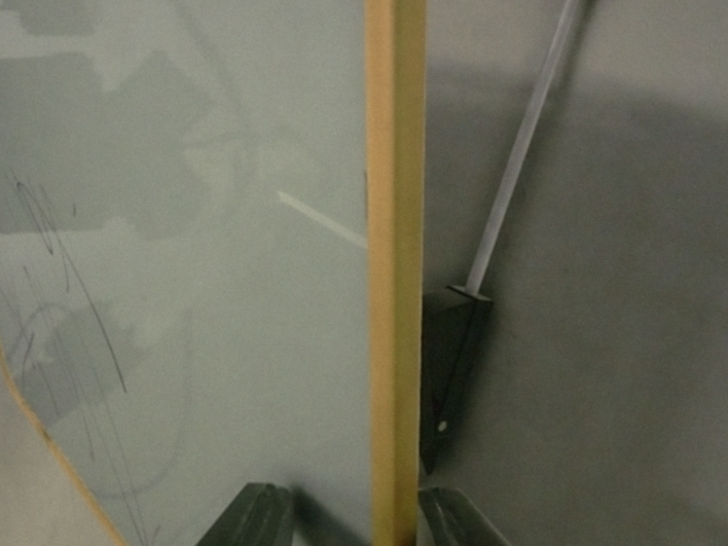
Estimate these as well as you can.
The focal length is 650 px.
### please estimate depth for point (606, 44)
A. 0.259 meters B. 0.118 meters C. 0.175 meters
C

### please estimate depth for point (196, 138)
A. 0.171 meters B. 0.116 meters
B

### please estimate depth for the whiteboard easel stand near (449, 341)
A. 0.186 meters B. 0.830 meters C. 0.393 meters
A

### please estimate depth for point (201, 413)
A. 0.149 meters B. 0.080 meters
A

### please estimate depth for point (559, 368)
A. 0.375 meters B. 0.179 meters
B

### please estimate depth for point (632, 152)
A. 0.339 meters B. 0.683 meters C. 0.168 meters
C

